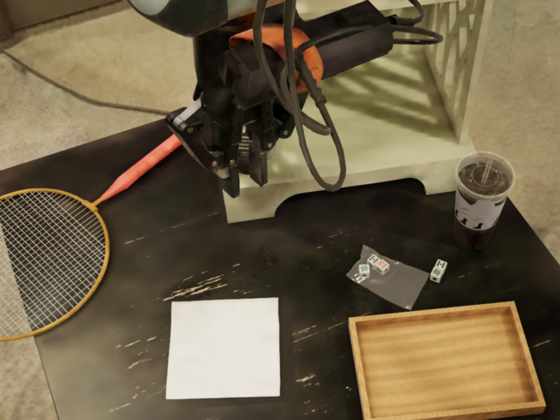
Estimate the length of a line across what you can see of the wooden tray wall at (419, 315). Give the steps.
True size ≈ 23.4 cm
Edge pixels: (354, 322), (510, 306)
Apparent size = √((510 − 354)² + (322 − 306)²) = 157 px
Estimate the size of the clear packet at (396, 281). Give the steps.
True size ≈ 10.9 cm
Edge pixels: (356, 262), (419, 292)
Apparent size = √((419 − 356)² + (292 − 262)²) = 70 px
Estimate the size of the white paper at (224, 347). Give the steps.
True size ≈ 16.5 cm
Edge pixels: (169, 350), (279, 346)
Apparent size = √((279 − 169)² + (350 − 346)²) = 110 px
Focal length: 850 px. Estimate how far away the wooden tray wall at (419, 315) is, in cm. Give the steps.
Depth = focal length × true size ÷ apparent size = 850 × 23.4 ÷ 157 = 126.7 cm
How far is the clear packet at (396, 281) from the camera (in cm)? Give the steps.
Depth = focal length × true size ÷ apparent size = 850 × 10.9 ÷ 70 = 132.4 cm
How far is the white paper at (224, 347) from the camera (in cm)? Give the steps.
Depth = focal length × true size ÷ apparent size = 850 × 16.5 ÷ 110 = 127.5 cm
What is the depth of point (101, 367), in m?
1.26
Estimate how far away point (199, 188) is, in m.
1.46
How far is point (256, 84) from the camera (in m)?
0.58
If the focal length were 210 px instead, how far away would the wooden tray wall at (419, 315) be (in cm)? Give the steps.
Depth = focal length × true size ÷ apparent size = 210 × 23.4 ÷ 157 = 31.3 cm
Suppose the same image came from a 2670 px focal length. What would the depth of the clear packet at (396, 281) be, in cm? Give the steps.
Depth = focal length × true size ÷ apparent size = 2670 × 10.9 ÷ 70 = 415.8 cm
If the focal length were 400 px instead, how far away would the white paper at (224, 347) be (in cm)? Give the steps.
Depth = focal length × true size ÷ apparent size = 400 × 16.5 ÷ 110 = 60.0 cm
